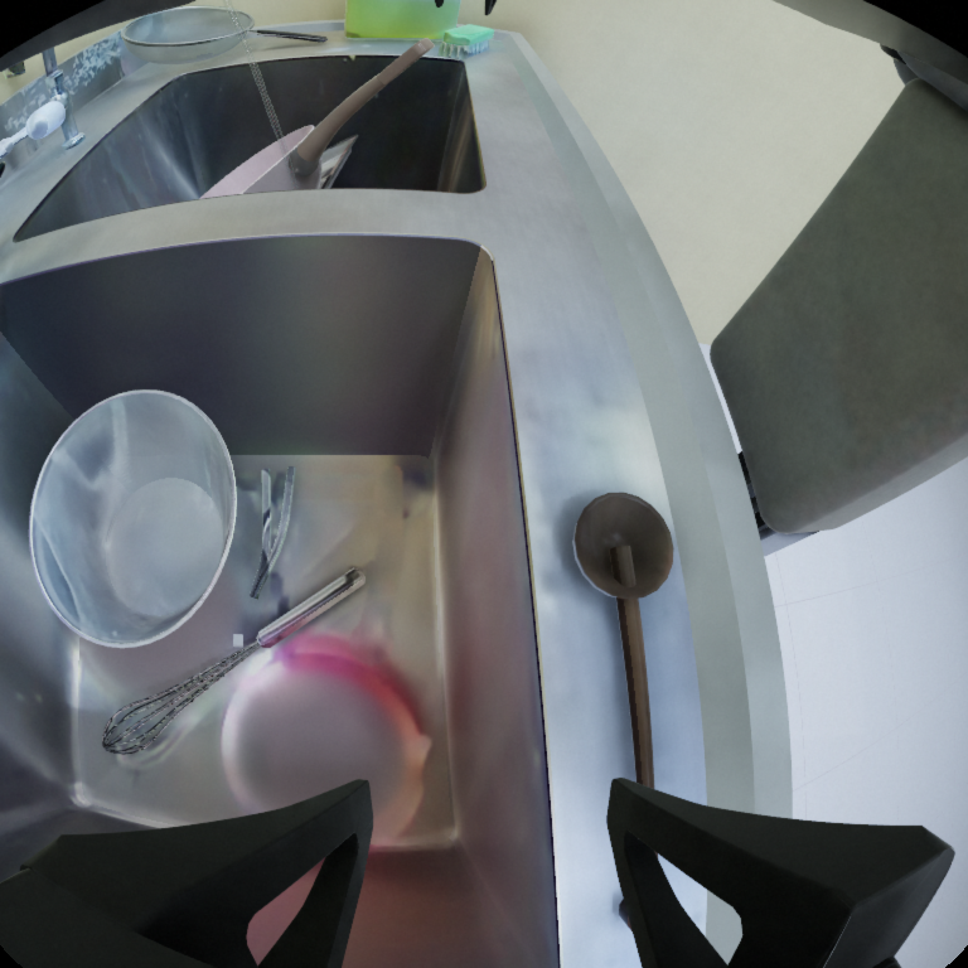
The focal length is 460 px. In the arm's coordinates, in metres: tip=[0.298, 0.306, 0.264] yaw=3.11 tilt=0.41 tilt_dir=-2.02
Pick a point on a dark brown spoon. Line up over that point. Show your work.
Dark brown spoon: pixel (618, 536)
Going straight down, the gripper lands at: (421, 708)
Gap right in the image ≈ 0.072 m
Gap up in the image ≈ 0.092 m
Image right, in the arm's axes = (cos(yaw), sin(yaw)) = (cos(3.11), sin(3.11)) = (-1.000, 0.032)
Image up, in the arm's axes = (-sin(yaw), cos(yaw)) = (-0.032, -1.000)
Move = gap right × image right + gap up × image up = 0.072 × (-1.000, 0.032) + 0.092 × (-0.032, -1.000) = (-0.075, -0.090) m
New position = tip + move = (0.298, 0.306) + (-0.075, -0.090) = (0.223, 0.216) m
Length of the move = √((-0.075)² + (-0.090)²) = 0.117 m
Lined up already (within 0.02 m)? 0.117 ≥ 0.02, so no
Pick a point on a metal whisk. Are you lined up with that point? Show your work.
Metal whisk: pixel (295, 616)
Going straight down, the gripper lands at: (421, 708)
Gap right in the image ≈ -0.127 m
Gap up in the image ≈ 0.081 m
Image right, in the arm's axes = (cos(yaw), sin(yaw)) = (cos(3.11), sin(3.11)) = (-1.000, 0.032)
Image up, in the arm's axes = (-sin(yaw), cos(yaw)) = (-0.032, -1.000)
Move = gap right × image right + gap up × image up = -0.127 × (-1.000, 0.032) + 0.081 × (-0.032, -1.000) = (0.124, -0.085) m
New position = tip + move = (0.298, 0.306) + (0.124, -0.085) = (0.422, 0.221) m
Length of the move = √(0.124² + (-0.085)²) = 0.150 m
Lined up (within 0.02 m)? 0.150 ≥ 0.02, so no
